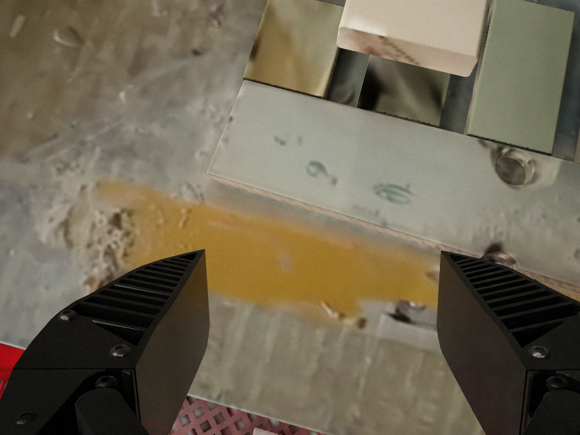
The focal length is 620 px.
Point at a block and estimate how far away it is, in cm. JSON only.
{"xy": [525, 54], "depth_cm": 35.3}
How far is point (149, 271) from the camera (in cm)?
15.5
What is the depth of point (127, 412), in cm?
9.8
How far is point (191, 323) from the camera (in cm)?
15.4
